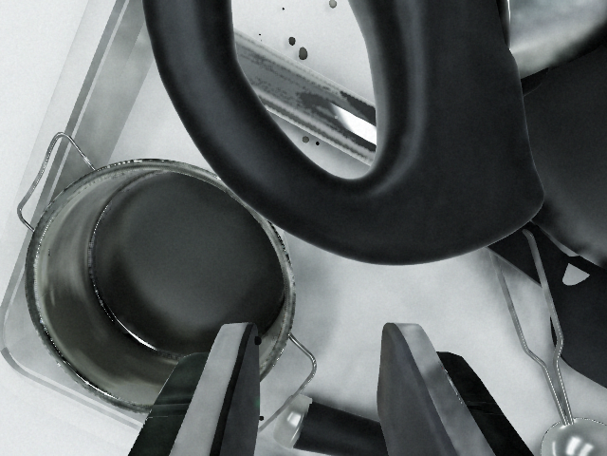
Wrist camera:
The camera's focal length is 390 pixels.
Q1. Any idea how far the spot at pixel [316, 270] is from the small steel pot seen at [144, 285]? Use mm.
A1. 78 mm

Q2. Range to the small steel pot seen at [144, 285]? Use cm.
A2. 17.5 cm

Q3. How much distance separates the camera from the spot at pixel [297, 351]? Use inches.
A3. 7.2 in

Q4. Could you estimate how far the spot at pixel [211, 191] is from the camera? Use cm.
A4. 16.7 cm

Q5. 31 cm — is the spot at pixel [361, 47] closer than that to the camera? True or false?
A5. True

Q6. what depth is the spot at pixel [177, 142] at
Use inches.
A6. 6.4 in

